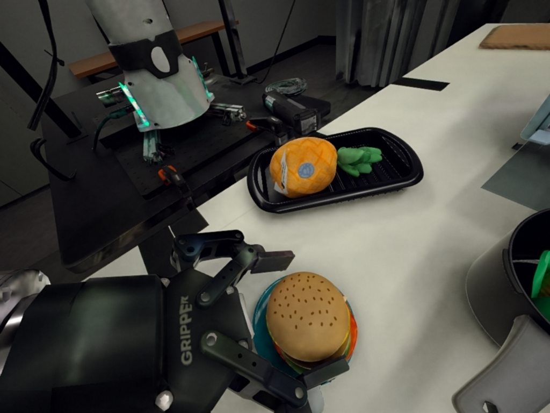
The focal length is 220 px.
Prompt: Looking at this photo, is the brown cutting board at (538, 39) farther from the camera than the toy hamburger at (309, 324)?
Response: Yes

Prompt: Of pixel (315, 290) and the orange toy at (302, 163), which lies nearer to the camera?
Response: Pixel (315, 290)

Prompt: please estimate depth for pixel (288, 164)
Response: 11.1 in

Prompt: What's the camera's distance to pixel (276, 180)?
Response: 12.0 in

